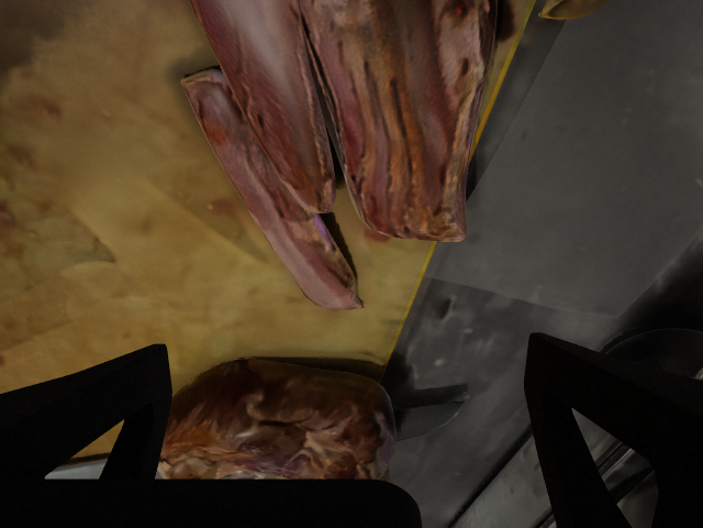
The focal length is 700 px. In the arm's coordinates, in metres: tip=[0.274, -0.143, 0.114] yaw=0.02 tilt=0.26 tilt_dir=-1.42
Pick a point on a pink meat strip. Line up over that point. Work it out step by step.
Pink meat strip: at (300, 235)
Where the gripper would land: (335, 58)
Offset right in the image ≈ -0.018 m
Offset up in the image ≈ -0.095 m
Image right, in the arm's axes = (cos(yaw), sin(yaw)) = (cos(0.02), sin(0.02)) = (1.000, 0.020)
Image up, in the arm's axes = (-sin(yaw), cos(yaw)) = (-0.020, 1.000)
Move = offset right × image right + offset up × image up = -0.018 × (1.000, 0.020) + (-0.095) × (-0.020, 1.000) = (-0.016, -0.095) m
New position = tip + move = (0.274, -0.143) + (-0.016, -0.095) = (0.258, -0.238) m
Distance to move = √((-0.016)² + (-0.095)²) = 0.096 m
Lined up before the move (within 0.02 m)? 0.096 ≥ 0.02, so no
